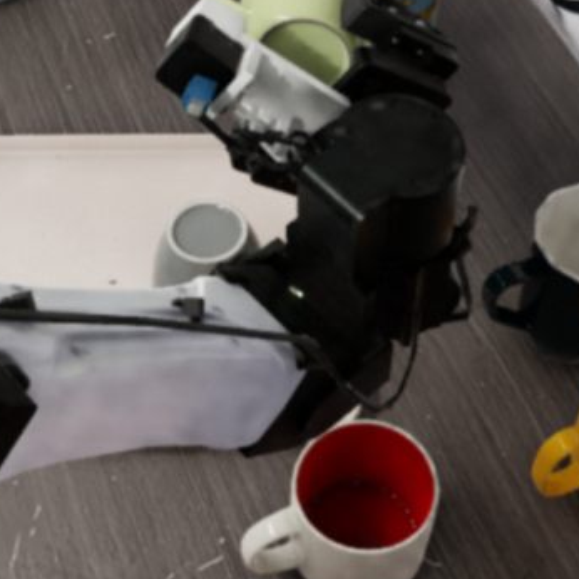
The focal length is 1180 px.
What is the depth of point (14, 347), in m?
0.370
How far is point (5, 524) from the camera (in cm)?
73.5
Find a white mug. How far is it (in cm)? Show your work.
Position in the image: (372, 522)
Endpoints: (291, 487), (429, 535)
Apparent span = √((429 − 291)² + (535 − 487)²) = 146 px
Physical span ≈ 8.3 cm
Distance from the camera = focal length × physical span ÷ apparent span = 1180 × 8.3 ÷ 146 = 67.1 cm
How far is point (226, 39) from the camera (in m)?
0.577
